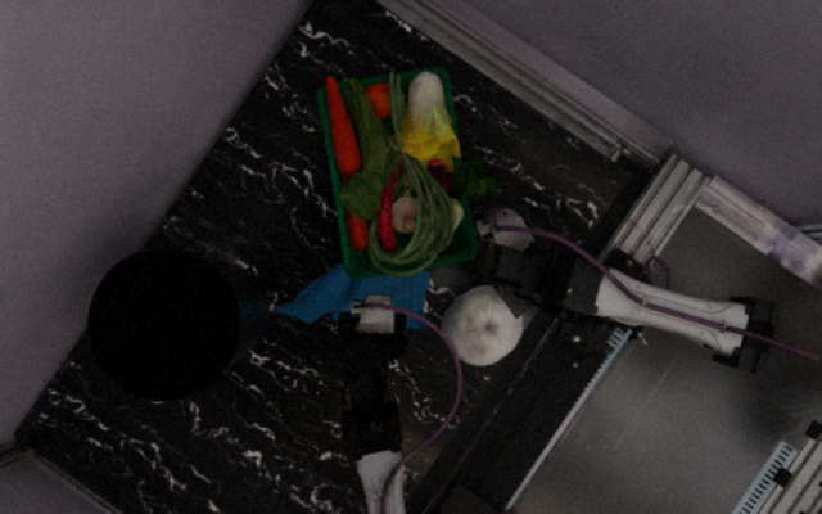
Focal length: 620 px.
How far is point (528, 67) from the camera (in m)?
1.24
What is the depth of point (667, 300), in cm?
77.4
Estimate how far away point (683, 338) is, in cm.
119.0
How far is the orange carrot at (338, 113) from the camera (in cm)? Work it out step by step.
Real size ~ 17.8 cm
Endpoints: (331, 77), (350, 172)
Apparent size = sqrt((350 - 331)**2 + (172 - 77)**2) = 97 px
Distance from the camera = focal length * real size / apparent size = 620 * 17.8 / 97 = 113.8 cm
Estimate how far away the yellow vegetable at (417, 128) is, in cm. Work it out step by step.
Real size ~ 11.1 cm
Endpoints: (393, 135), (451, 119)
Apparent size = sqrt((451 - 393)**2 + (135 - 119)**2) = 60 px
Distance from the camera = focal length * real size / apparent size = 620 * 11.1 / 60 = 114.7 cm
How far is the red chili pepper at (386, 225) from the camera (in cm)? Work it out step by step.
Real size ~ 11.0 cm
Endpoints: (386, 249), (387, 188)
Apparent size = sqrt((387 - 386)**2 + (249 - 188)**2) = 61 px
Distance from the camera = focal length * real size / apparent size = 620 * 11.0 / 61 = 111.8 cm
